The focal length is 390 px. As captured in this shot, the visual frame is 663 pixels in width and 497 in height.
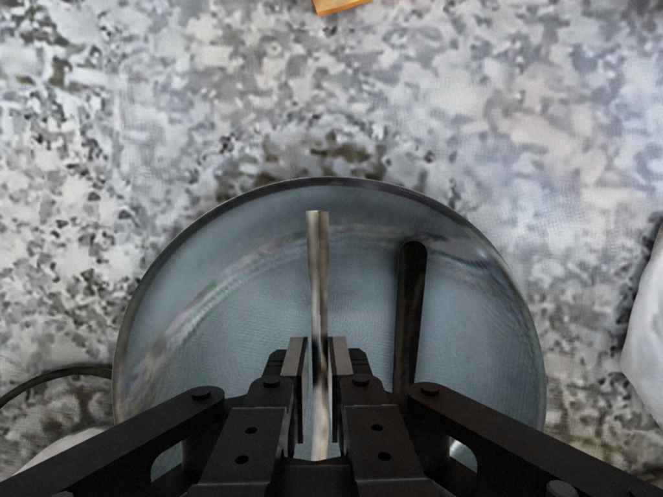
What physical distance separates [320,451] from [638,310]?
17.2cm

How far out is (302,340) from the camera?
0.148m

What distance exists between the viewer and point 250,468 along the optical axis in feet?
0.226

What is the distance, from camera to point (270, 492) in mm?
65

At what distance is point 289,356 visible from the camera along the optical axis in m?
0.132

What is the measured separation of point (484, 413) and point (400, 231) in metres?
0.106

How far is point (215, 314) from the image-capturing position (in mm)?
198

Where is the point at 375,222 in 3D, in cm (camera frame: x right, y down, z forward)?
(2.1, -1.3, 18.9)

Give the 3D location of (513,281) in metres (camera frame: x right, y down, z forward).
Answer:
(0.074, 0.013, 0.160)

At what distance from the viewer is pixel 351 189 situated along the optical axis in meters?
0.163

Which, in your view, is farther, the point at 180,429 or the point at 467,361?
the point at 467,361

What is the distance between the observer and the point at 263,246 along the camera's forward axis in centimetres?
19.3

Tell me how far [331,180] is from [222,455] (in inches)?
4.20

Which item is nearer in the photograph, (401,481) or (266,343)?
(401,481)

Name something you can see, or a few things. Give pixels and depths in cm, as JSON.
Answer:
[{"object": "silver metal utensil", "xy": [316, 237], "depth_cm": 14.2}, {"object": "dark wire roll holder", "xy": [72, 371], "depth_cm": 20.9}]

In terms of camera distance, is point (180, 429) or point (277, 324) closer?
point (180, 429)

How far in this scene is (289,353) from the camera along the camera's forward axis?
0.135 m
